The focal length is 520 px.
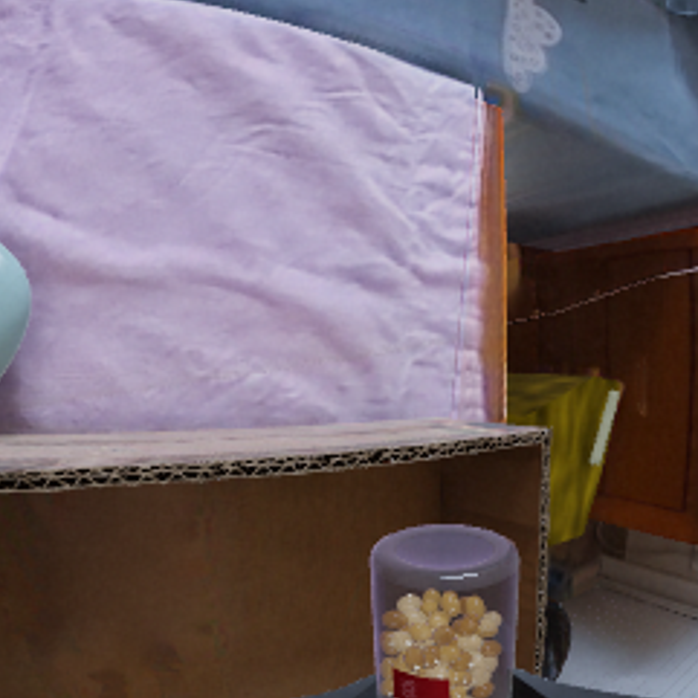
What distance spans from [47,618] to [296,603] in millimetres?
100

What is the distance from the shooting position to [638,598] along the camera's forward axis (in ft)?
3.278

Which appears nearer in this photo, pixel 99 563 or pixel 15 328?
pixel 15 328

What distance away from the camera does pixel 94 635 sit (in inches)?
6.24

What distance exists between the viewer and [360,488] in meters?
0.210

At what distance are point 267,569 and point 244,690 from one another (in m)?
0.059

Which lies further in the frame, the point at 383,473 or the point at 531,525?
the point at 383,473

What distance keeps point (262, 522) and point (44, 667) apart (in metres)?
0.109

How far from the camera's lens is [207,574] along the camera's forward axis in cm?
18.0

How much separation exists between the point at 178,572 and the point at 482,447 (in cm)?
12.0

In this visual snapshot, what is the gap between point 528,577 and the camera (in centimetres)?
18.3

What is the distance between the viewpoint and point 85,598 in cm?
15.9

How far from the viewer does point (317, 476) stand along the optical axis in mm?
201

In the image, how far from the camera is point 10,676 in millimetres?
141

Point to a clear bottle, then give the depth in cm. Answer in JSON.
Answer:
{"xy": [427, 676], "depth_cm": 11.4}

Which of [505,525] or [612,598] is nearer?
[505,525]

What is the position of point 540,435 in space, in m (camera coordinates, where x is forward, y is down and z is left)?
(0.177, 0.032, -0.069)

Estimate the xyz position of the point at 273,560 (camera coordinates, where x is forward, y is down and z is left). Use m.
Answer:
(0.192, 0.083, 0.032)
